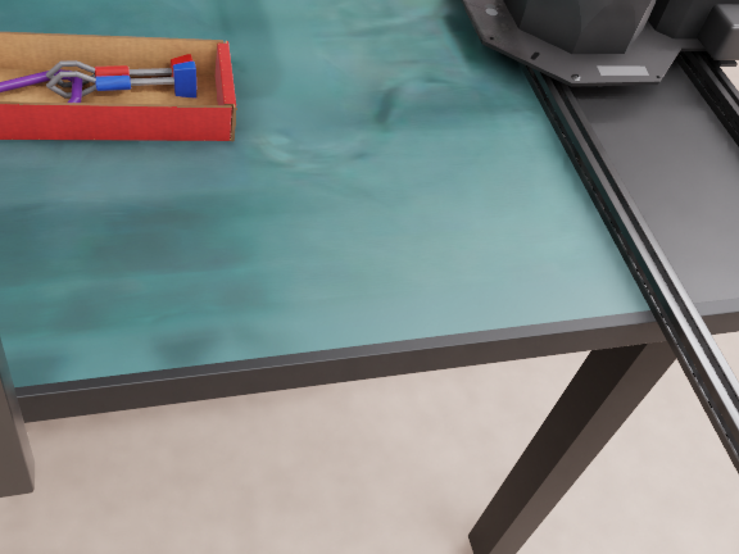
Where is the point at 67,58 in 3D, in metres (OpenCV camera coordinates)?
(-0.224, -0.162, 0.614)

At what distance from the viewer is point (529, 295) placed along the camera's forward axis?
561 millimetres

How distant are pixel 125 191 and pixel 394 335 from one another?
0.208 m

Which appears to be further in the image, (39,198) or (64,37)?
(64,37)

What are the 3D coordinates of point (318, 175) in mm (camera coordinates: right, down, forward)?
(-37, -75, 601)

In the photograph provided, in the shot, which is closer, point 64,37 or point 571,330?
point 571,330

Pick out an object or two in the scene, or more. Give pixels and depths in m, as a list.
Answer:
- blue climbing nut [180,72]: 0.605 m
- red climbing nut [62,64]: 0.592 m
- carabiner [14,82]: 0.592 m

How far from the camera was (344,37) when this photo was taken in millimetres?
712

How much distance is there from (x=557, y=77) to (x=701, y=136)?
14.5 centimetres

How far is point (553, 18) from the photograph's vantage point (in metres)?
0.690

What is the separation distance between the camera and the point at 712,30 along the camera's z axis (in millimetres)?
728

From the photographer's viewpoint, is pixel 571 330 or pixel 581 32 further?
pixel 581 32

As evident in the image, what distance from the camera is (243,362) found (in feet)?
1.611

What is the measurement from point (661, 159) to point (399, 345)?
313 mm

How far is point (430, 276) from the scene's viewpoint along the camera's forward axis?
1.829ft

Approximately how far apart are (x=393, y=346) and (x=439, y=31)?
0.354 metres

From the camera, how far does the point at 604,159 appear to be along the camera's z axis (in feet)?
2.090

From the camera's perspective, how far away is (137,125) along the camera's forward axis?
0.579 metres
